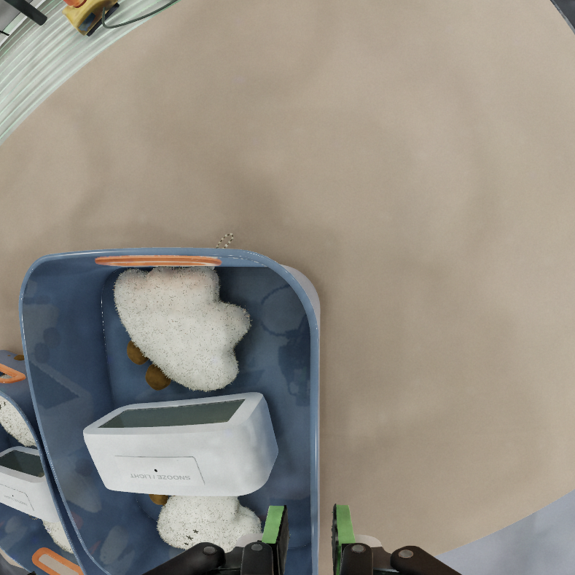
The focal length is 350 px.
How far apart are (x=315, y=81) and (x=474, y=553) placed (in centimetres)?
184.0

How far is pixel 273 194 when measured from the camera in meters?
0.247

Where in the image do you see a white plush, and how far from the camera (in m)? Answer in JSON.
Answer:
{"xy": [184, 329], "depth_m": 0.210}

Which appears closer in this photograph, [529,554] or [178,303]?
[178,303]

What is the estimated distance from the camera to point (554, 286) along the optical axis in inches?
8.43

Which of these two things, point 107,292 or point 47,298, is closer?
point 47,298

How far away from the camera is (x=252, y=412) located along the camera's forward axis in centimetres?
20.6

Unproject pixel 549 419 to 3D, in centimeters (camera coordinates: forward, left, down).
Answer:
(22.2, -21.9, 11.6)

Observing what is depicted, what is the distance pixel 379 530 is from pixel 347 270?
0.238 m

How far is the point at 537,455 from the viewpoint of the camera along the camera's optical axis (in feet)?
0.741

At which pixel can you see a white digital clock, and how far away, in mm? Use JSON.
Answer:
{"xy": [226, 426], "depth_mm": 189}

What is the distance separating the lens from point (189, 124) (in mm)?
255

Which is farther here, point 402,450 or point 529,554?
point 529,554

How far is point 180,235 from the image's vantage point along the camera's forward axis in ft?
0.864

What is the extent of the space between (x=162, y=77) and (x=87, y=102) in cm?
9.0

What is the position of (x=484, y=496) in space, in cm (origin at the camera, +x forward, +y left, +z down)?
(23.7, -17.1, 19.1)

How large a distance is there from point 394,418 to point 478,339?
88mm

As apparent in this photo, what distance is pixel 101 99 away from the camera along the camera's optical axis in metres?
0.269

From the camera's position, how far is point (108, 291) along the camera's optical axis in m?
0.269
